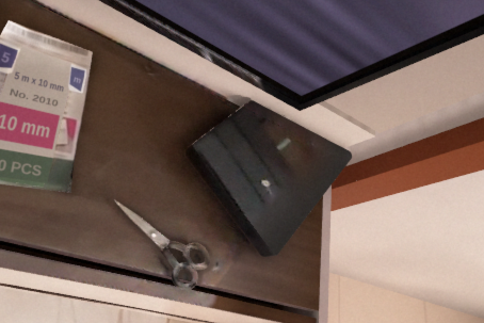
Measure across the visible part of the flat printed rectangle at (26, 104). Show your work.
Real size ≈ 17.1 cm
Edges: (13, 185), (38, 32)
Apparent size = √((38 − 13)² + (185 − 32)²) = 155 px
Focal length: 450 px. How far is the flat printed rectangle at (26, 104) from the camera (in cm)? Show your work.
Depth = focal length × real size ÷ apparent size = 450 × 17.1 ÷ 155 = 49.6 cm
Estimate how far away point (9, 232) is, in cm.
43.2
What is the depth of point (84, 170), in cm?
50.0
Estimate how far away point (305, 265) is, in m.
0.66
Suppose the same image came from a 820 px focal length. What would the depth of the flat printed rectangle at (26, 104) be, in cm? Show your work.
Depth = focal length × real size ÷ apparent size = 820 × 17.1 ÷ 155 = 90.5 cm
